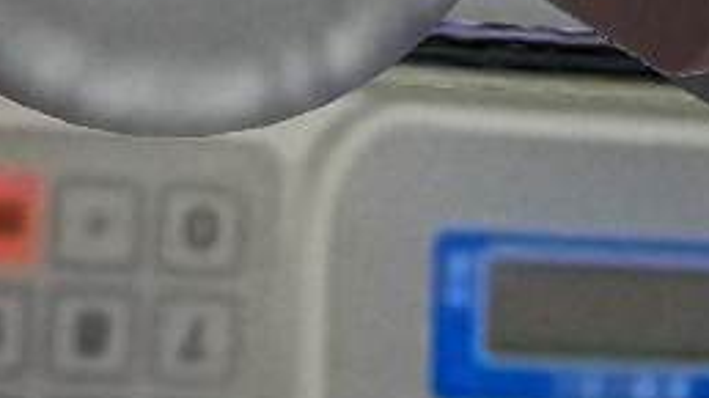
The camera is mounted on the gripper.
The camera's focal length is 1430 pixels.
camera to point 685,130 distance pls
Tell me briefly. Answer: Seen from the camera, point 685,130 lies at a depth of 264 mm.
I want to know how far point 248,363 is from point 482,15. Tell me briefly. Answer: Point 482,15 lies at a distance from point 248,363 of about 84 mm.
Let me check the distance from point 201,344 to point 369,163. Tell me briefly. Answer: Point 369,163 lies at a distance from point 201,344 of about 43 mm.
